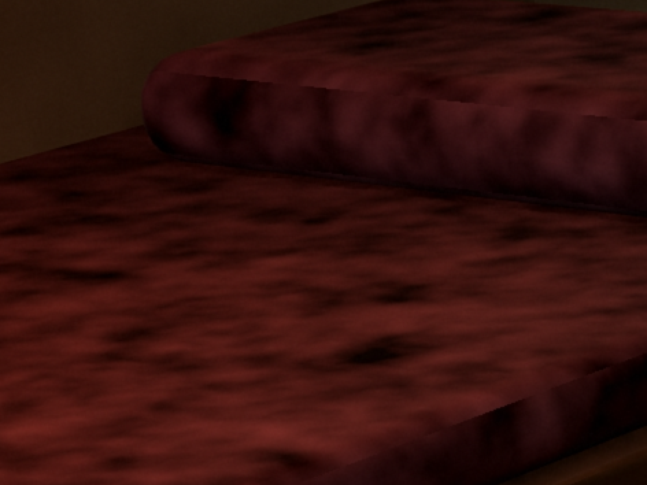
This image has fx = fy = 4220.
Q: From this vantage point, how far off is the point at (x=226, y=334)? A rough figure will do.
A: 2.8 m
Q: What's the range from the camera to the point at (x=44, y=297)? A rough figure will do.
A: 3.0 m
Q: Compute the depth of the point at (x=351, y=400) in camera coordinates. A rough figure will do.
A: 2.6 m
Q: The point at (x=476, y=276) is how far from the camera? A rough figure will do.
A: 2.9 m
